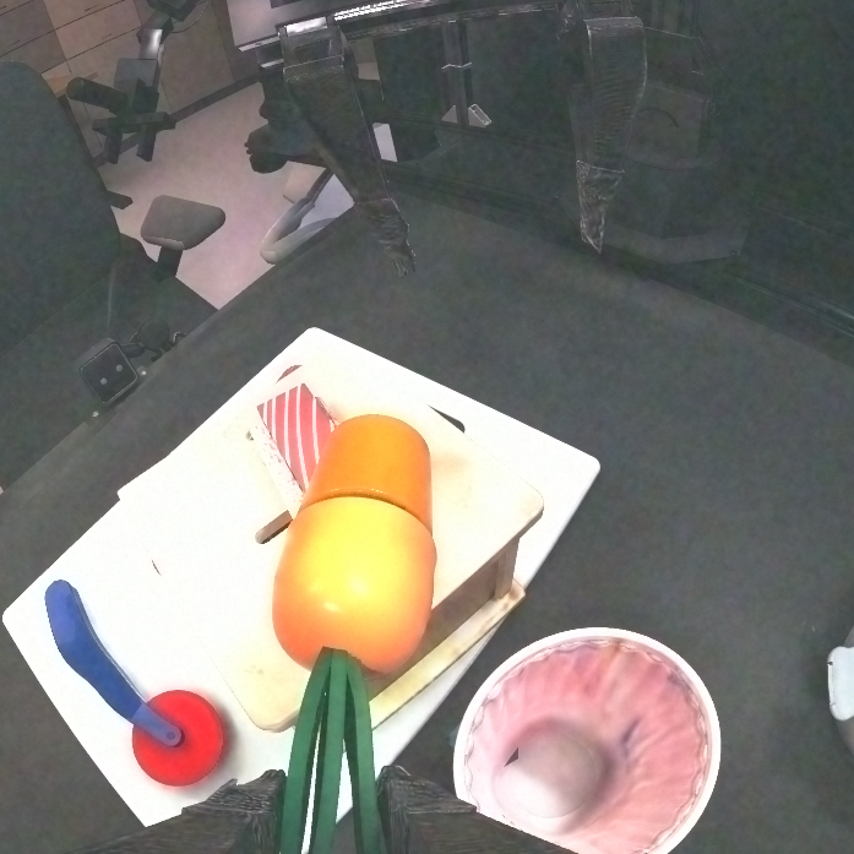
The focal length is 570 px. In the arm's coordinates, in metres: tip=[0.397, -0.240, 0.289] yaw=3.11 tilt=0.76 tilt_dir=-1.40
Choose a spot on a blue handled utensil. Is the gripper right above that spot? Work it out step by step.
Blue handled utensil: pixel (175, 719)
Going straight down, the gripper lands at: (410, 800)
Error right in the image ≈ -0.128 m
Error up in the image ≈ 0.043 m
Image right, in the arm's axes = (cos(yaw), sin(yaw)) = (cos(3.11), sin(3.11)) = (-1.000, 0.032)
Image up, in the arm's axes = (-sin(yaw), cos(yaw)) = (-0.032, -1.000)
Move = error right × image right + error up × image up = -0.128 × (-1.000, 0.032) + 0.043 × (-0.032, -1.000) = (0.127, -0.047) m
Goal = tip + move = (0.397, -0.240) + (0.127, -0.047) = (0.524, -0.287) m
Distance to move = √(0.127² + (-0.047)²) = 0.135 m
Lined up (within 0.02 m)? 0.135 ≥ 0.02, so no
